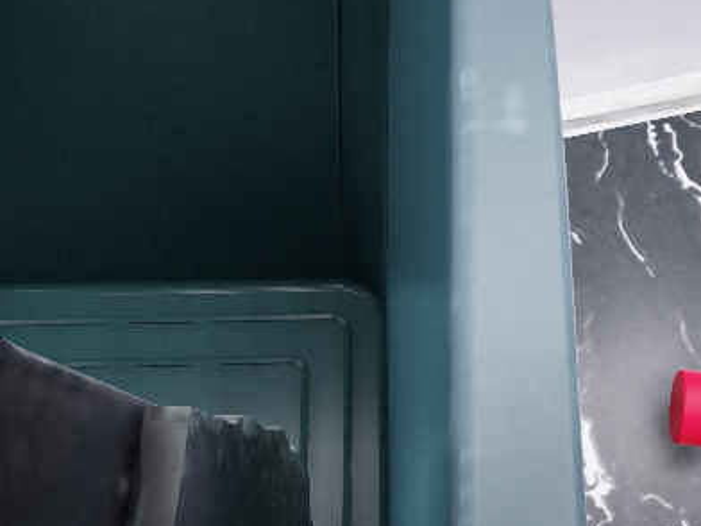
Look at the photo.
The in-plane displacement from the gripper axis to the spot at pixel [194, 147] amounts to 11.4 centimetres left and 10.0 centimetres down.
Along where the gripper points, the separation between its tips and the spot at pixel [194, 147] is 30.0 centimetres.
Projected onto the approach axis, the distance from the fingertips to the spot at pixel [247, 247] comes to 33.4 centimetres.
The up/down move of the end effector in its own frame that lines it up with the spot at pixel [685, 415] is 20.0 centimetres down.
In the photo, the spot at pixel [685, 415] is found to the right of the gripper.
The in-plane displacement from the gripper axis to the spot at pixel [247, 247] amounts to 10.5 centimetres left and 16.2 centimetres down.
